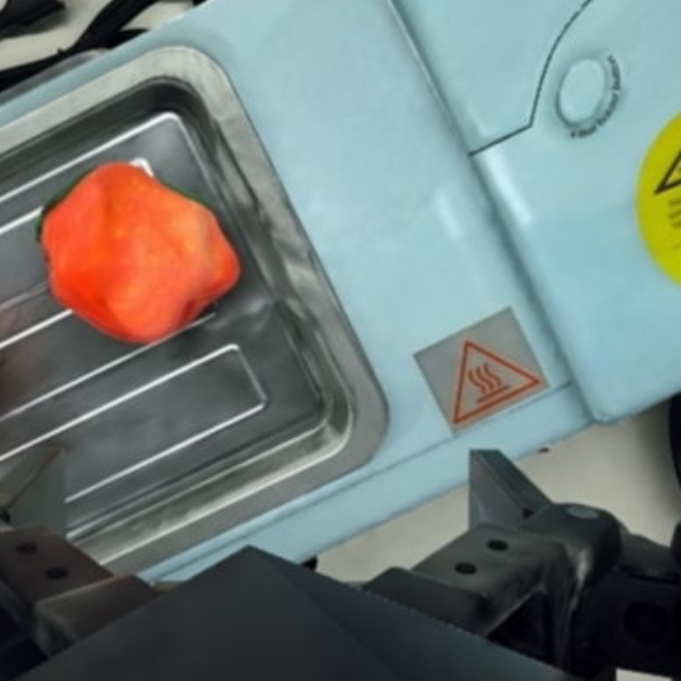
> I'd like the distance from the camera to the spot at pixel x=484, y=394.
That's 269 millimetres.
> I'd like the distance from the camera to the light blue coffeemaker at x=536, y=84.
That's 244 millimetres.
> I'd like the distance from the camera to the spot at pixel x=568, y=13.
That's 240 millimetres.
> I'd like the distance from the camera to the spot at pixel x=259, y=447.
That's 278 millimetres.
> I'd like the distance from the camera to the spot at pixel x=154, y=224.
That's 221 millimetres.
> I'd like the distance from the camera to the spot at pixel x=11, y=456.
That's 273 millimetres.
